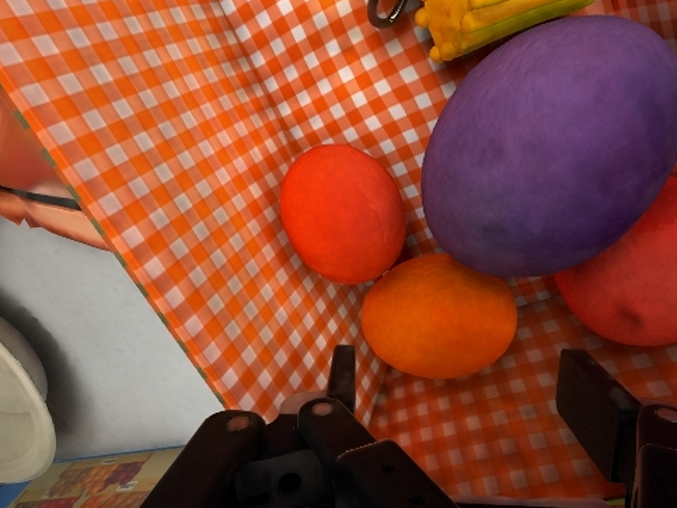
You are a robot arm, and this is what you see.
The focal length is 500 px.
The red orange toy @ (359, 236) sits 7in from the camera.
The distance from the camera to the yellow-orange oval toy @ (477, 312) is 7in.
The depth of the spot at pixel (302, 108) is 8in.
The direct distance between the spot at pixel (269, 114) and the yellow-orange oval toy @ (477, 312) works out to 4in.
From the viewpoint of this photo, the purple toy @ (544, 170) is 5in away.
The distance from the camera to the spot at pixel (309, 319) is 8in.
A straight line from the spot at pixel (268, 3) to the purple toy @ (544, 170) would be 5in long.
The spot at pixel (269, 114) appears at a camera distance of 8in.
